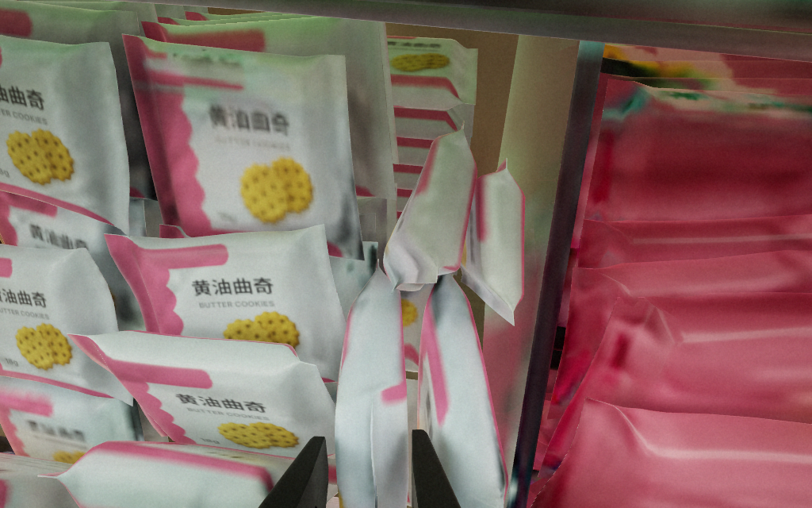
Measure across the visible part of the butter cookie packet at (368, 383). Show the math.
True span: about 1.8 cm
Edges: (337, 384), (406, 383)
Apparent span = sqrt((406 - 337)^2 + (384 - 383)^2) = 69 px
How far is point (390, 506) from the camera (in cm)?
12.1
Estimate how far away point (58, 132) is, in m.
0.141
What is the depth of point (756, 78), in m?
0.143
